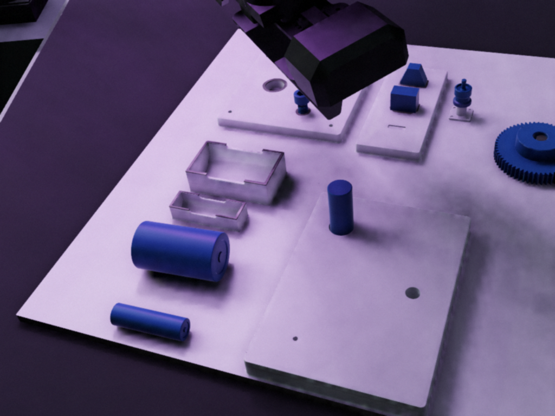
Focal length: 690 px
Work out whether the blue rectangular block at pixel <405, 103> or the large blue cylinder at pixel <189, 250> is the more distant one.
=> The blue rectangular block
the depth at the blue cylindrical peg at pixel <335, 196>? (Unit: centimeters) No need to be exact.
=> 44 cm
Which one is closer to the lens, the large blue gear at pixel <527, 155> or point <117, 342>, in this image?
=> Point <117, 342>
